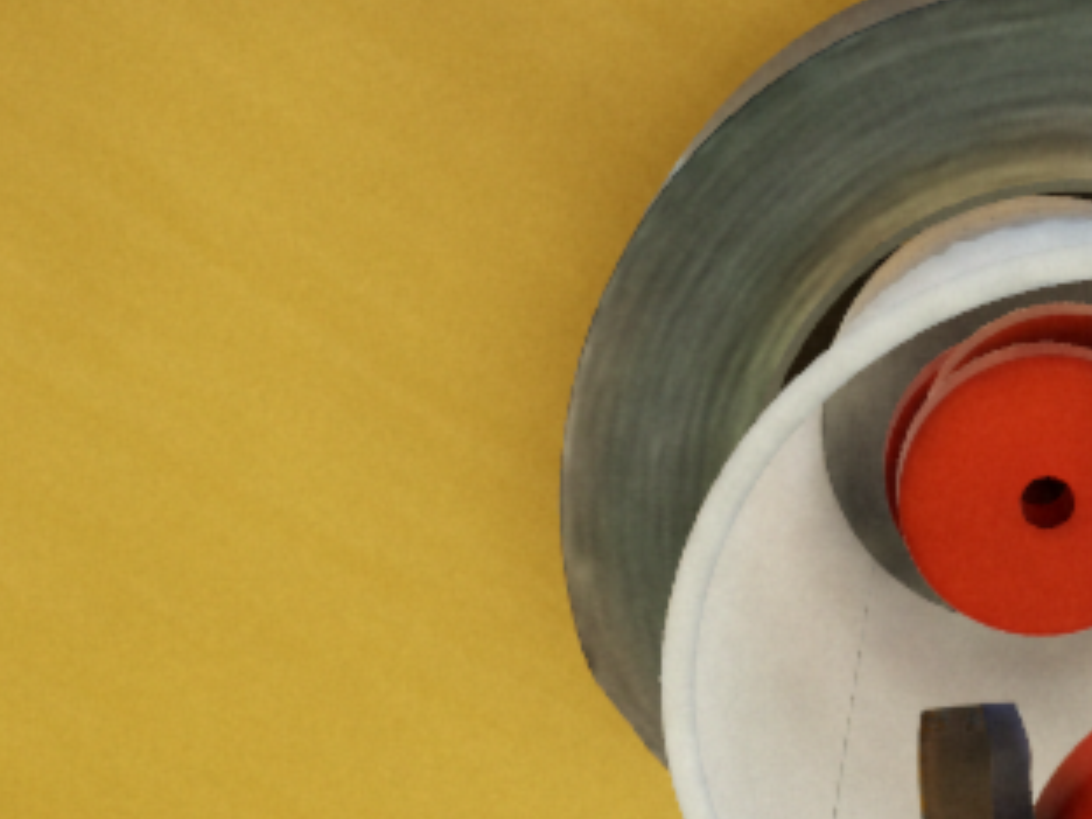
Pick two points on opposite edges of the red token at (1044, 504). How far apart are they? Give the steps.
Physical size ~ 3.7 cm
Edges: (1044, 343), (1044, 637)
Apparent size = 637 - 343 = 294 px
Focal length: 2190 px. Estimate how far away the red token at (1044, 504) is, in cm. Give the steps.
Depth = focal length * physical size / apparent size = 2190 * 3.7 / 294 = 27.6 cm
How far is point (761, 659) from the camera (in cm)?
24.2
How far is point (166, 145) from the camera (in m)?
0.296
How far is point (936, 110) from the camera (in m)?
0.250
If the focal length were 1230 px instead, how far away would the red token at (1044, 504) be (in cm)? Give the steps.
Depth = focal length * physical size / apparent size = 1230 * 3.7 / 294 = 15.5 cm
